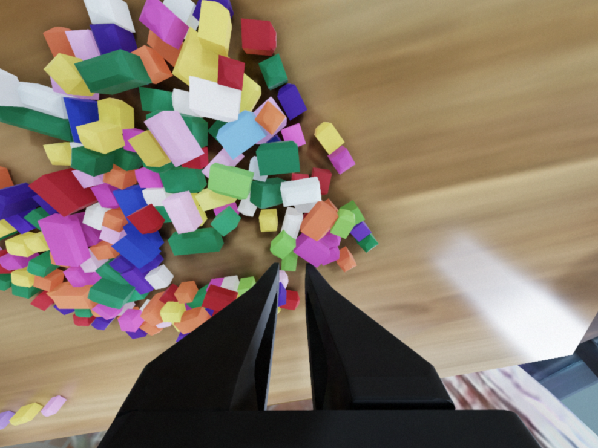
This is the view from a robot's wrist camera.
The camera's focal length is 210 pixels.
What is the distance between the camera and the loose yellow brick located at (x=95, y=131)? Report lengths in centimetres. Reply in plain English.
From the viewpoint of this photo, the loose yellow brick located at (x=95, y=131) is 7.6 cm away.
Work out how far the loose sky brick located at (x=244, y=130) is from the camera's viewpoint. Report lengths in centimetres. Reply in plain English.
In camera coordinates, the loose sky brick located at (x=244, y=130) has a depth of 7.9 cm.
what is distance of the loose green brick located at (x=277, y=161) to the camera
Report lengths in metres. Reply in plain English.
The camera is separated from the loose green brick located at (x=277, y=161) by 0.083 m.
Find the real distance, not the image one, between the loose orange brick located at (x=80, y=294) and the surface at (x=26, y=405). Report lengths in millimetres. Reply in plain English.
A string stretched from the loose orange brick located at (x=80, y=294) to the surface at (x=26, y=405) would measure 196 mm.
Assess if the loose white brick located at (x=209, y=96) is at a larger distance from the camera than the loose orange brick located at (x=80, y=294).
No.
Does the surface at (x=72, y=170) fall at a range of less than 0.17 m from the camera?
Yes.
